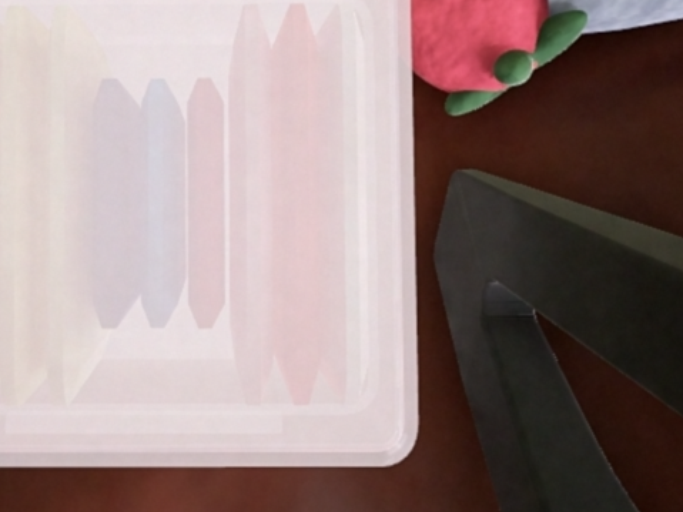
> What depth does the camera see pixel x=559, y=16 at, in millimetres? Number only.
85
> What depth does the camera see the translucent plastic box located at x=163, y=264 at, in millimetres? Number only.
59
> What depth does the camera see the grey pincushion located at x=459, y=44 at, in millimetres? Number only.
85
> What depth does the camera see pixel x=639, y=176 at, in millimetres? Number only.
99
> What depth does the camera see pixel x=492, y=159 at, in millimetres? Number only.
101
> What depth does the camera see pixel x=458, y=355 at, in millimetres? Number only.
86
